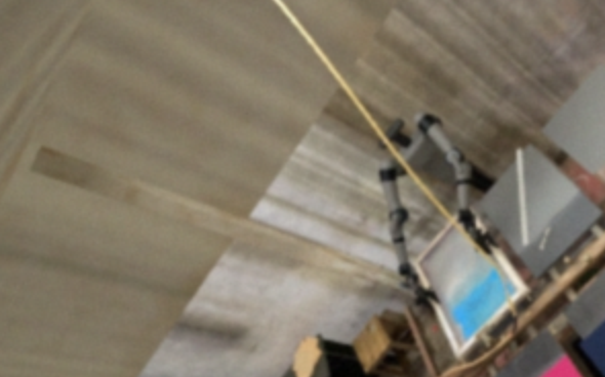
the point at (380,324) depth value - 330 cm
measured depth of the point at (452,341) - 211 cm
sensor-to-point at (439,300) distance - 232 cm
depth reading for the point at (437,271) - 242 cm
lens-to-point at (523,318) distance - 182 cm
